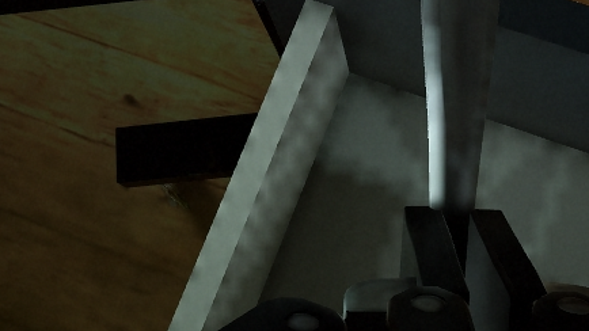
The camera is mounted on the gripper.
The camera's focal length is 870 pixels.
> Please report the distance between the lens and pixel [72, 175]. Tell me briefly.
About 1.2 meters.
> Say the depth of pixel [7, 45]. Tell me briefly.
About 1.3 meters.
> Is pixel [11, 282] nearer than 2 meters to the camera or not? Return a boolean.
true
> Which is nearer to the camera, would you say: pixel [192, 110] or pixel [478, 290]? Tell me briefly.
Pixel [478, 290], it seems.
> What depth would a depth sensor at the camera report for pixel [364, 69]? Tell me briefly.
About 0.4 meters from the camera.
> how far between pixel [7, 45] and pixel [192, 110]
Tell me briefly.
roughly 0.3 meters
